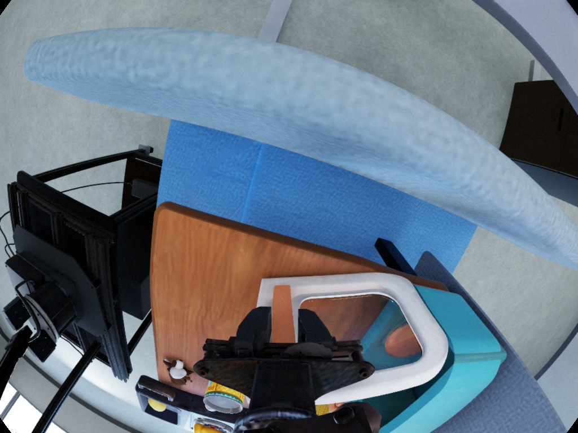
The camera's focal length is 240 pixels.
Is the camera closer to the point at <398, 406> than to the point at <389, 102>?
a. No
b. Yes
a
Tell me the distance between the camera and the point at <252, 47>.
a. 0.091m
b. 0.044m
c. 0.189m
a
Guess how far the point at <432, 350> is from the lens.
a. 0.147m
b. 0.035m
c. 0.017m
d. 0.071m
a
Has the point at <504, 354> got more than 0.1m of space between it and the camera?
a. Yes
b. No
a
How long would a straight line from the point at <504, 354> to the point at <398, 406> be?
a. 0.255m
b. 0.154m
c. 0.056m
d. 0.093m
b
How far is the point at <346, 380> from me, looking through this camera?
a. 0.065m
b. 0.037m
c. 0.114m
c
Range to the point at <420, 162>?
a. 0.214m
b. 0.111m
b
